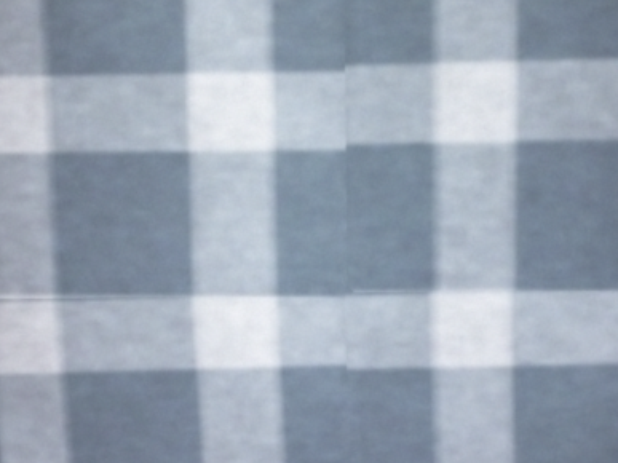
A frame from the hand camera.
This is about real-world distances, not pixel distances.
What distance is there between the point at (518,75) and the point at (310,181)? Reply in plain English. The point at (310,181) lies at a distance from the point at (518,75) of about 1.6 inches.
How far is the point at (289,457) from me, looking through this camera? Reply in plain English. Measured from the camera, the point at (289,457) is 7.7 inches away.
Camera distance of the point at (422,149)? Reply in plain English. The point at (422,149) is at a depth of 7.4 inches.
How far from the camera would you say the point at (74,336) is? Reply in plain English. The camera sees the point at (74,336) at a depth of 7.8 inches.
Estimate the distance that separates the point at (422,149) and the point at (289,457). Reply in plain English. The point at (422,149) and the point at (289,457) are 2.4 inches apart.
Check: the point at (310,181) nearer than 5 inches to camera? no
From the camera, how far is the point at (307,377)? Reply in plain English. The range from the camera to the point at (307,377) is 7.6 inches.
